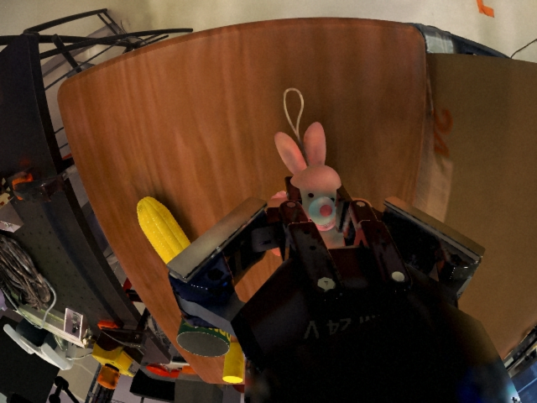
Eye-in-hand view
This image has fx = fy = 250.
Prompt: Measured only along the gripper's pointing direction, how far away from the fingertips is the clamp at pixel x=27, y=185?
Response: 0.029 meters

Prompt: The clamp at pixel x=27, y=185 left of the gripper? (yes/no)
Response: Yes

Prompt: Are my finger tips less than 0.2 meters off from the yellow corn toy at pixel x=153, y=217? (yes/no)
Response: Yes

